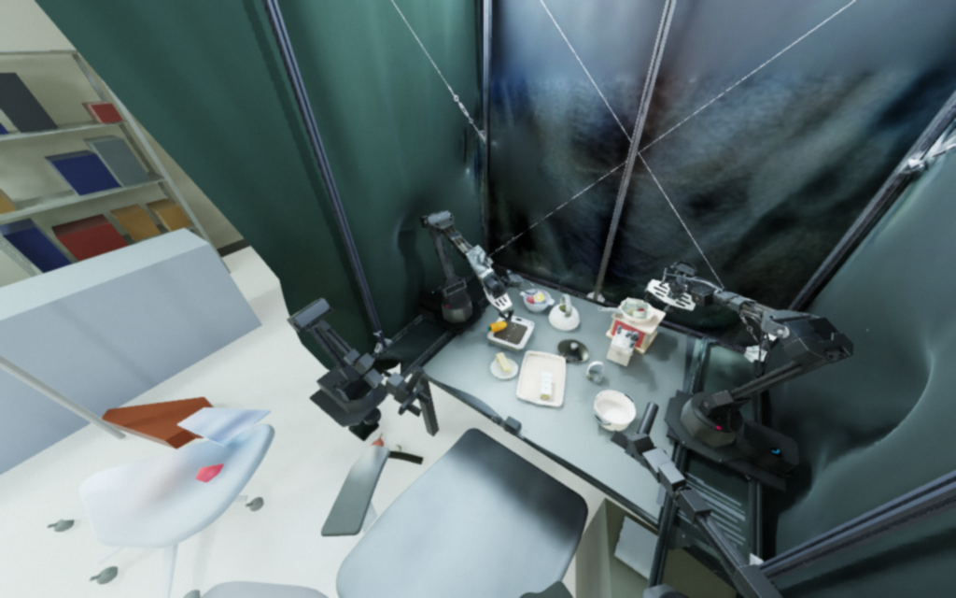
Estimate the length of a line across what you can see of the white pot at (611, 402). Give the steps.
Real span ≈ 12.6 cm
Edge pixels: (593, 410), (635, 410)
Span in pixels = 635 - 593 = 42 px
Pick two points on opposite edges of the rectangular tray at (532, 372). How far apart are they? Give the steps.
Real span ≈ 15.5 cm
Edge pixels: (520, 374), (564, 382)
Span in pixels = √((564 - 520)² + (382 - 374)²) = 45 px
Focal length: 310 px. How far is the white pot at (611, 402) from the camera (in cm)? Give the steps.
Depth = focal length × real span / span in pixels = 310 × 12.6 / 42 = 93.0 cm
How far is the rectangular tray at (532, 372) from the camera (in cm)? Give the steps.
Depth = focal length × real span / span in pixels = 310 × 15.5 / 45 = 106.8 cm
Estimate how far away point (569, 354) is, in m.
1.150
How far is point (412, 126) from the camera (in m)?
1.010
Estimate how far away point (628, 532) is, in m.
0.888
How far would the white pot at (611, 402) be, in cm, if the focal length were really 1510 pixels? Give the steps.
Depth = focal length × real span / span in pixels = 1510 × 12.6 / 42 = 453.0 cm
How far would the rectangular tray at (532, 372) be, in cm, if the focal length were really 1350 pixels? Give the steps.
Depth = focal length × real span / span in pixels = 1350 × 15.5 / 45 = 465.0 cm
